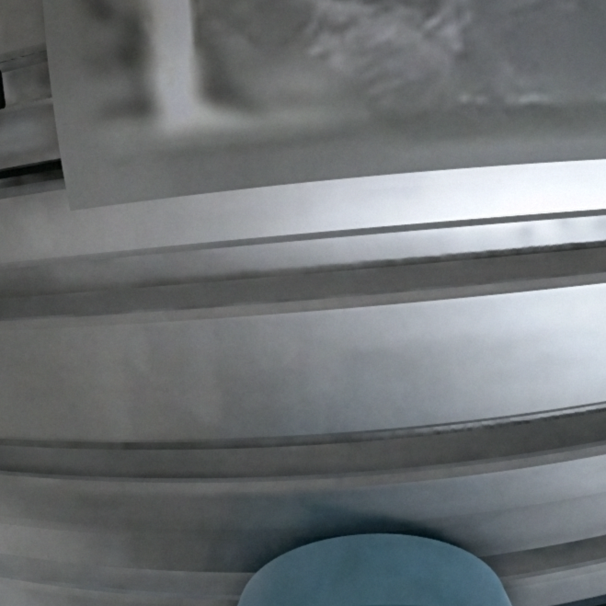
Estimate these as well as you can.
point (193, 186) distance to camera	71 millimeters
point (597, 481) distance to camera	84 millimeters
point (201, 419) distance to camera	84 millimeters
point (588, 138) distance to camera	64 millimeters
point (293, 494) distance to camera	88 millimeters
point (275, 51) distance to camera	64 millimeters
